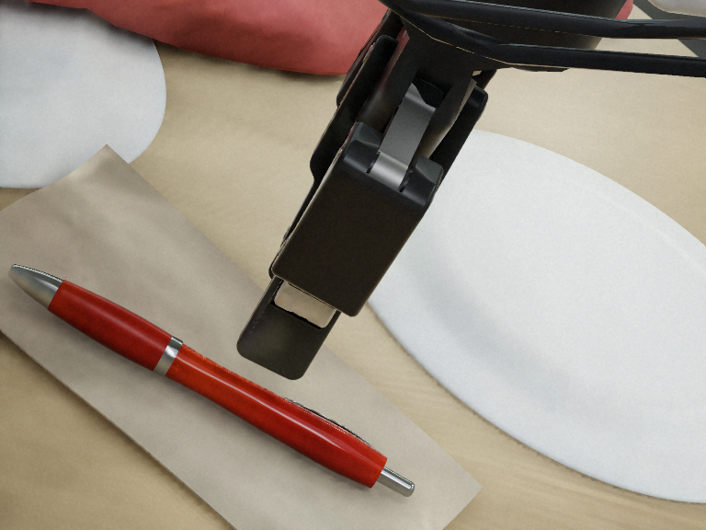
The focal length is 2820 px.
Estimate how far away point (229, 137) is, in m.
0.98
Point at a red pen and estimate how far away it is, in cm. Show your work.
Pixel: (143, 339)
Edges: (10, 269), (414, 490)
Size in pixels = √((414 − 10)² + (490 − 269)²) = 460 px
Real size ≈ 13.8 cm
Distance = focal length × real size ÷ size in pixels = 2820 × 13.8 ÷ 460 = 84.6 cm
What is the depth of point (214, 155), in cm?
96.5
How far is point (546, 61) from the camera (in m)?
0.59
